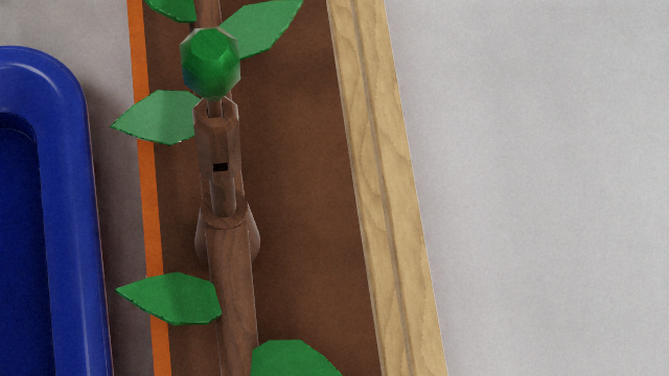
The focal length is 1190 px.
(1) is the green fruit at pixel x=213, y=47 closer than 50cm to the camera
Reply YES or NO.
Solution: YES
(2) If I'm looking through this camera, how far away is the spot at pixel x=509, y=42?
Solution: 53cm
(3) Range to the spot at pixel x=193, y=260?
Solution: 43cm
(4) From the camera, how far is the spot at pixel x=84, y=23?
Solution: 52cm
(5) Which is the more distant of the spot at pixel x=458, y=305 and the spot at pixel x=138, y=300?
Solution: the spot at pixel x=458, y=305
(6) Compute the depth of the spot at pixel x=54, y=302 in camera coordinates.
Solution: 45cm
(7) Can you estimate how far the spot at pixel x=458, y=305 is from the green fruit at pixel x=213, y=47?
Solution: 21cm
